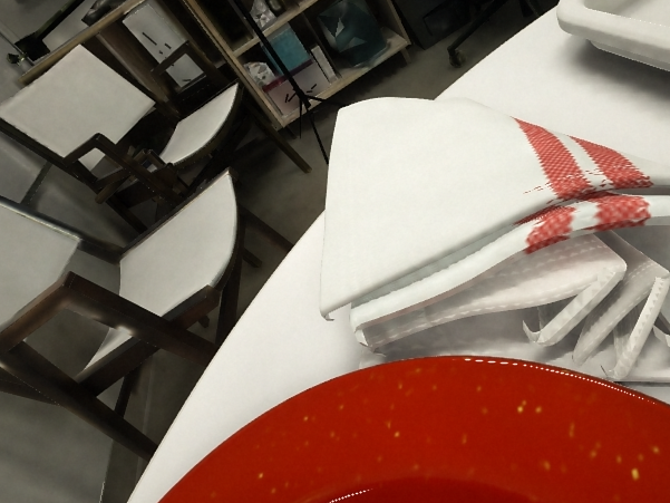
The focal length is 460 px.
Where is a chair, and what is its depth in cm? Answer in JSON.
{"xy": [99, 135], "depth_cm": 128.6}
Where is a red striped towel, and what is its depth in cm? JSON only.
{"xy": [528, 245], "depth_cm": 13.7}
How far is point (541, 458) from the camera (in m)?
0.12
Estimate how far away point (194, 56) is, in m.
1.59
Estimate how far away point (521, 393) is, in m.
0.13
